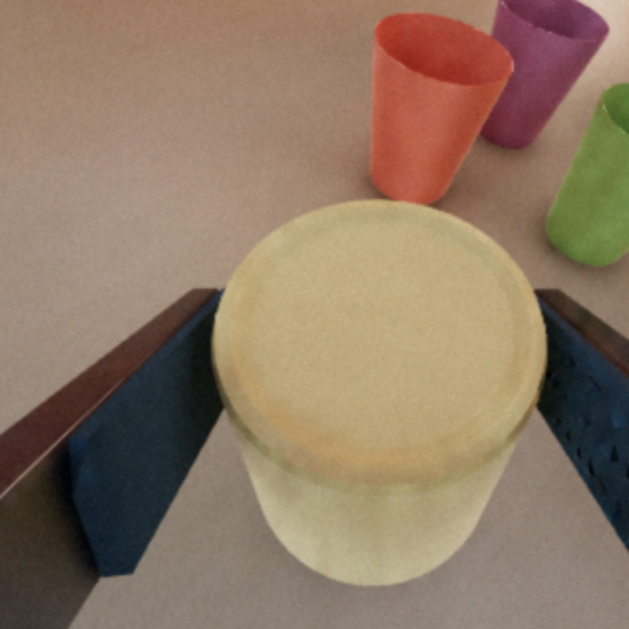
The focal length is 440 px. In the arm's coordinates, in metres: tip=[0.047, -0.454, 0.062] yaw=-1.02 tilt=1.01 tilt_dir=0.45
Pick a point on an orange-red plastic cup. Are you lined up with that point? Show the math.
Orange-red plastic cup: at (417, 110)
Where the gripper would land, going straight down: (332, 471)
Error right in the image: about 0.030 m
Error up in the image: about 0.168 m
Image right, in the arm's axes = (cos(yaw), sin(yaw)) = (cos(-1.02), sin(-1.02)) = (0.523, -0.852)
Image up, in the arm's axes = (-sin(yaw), cos(yaw)) = (0.852, 0.523)
Move = error right * image right + error up * image up = 0.030 * (0.523, -0.852) + 0.168 * (0.852, 0.523) = (0.159, 0.062) m
Target = tip + move = (0.047, -0.454) + (0.159, 0.062) = (0.206, -0.392) m
Distance to move = sqrt(0.159^2 + 0.062^2) = 0.171 m
Lined up (within 0.02 m)? 0.171 >= 0.02, so no
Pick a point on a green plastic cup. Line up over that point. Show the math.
Green plastic cup: at (596, 225)
Where the gripper would land, going straight down: (332, 471)
Error right in the image: about 0.144 m
Error up in the image: about 0.141 m
Image right, in the arm's axes = (cos(yaw), sin(yaw)) = (cos(-1.02), sin(-1.02)) = (0.523, -0.852)
Image up, in the arm's axes = (-sin(yaw), cos(yaw)) = (0.852, 0.523)
Move = error right * image right + error up * image up = 0.144 * (0.523, -0.852) + 0.141 * (0.852, 0.523) = (0.195, -0.049) m
Target = tip + move = (0.047, -0.454) + (0.195, -0.049) = (0.242, -0.503) m
Distance to move = sqrt(0.195^2 + (-0.049)^2) = 0.201 m
Lined up before the move (within 0.02 m)? 0.201 >= 0.02, so no
